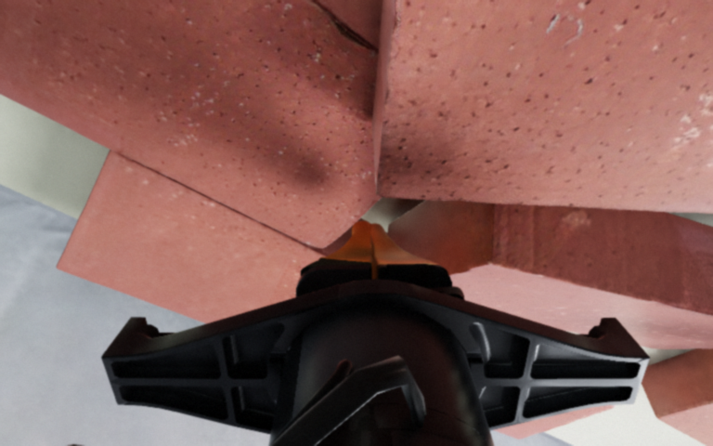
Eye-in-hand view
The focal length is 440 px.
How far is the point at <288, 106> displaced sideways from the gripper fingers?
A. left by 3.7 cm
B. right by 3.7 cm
A. left by 3.7 cm
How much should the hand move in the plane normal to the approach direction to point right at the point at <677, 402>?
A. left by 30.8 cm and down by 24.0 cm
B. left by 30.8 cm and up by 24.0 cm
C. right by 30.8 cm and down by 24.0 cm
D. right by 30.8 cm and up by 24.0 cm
C. right by 30.8 cm and down by 24.0 cm
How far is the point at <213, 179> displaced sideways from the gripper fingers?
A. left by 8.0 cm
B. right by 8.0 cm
A. left by 8.0 cm
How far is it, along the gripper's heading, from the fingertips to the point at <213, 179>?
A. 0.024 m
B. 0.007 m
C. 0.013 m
A. 0.024 m
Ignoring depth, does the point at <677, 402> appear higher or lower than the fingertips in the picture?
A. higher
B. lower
B. lower
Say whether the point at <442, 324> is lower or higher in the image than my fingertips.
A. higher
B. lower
B. lower
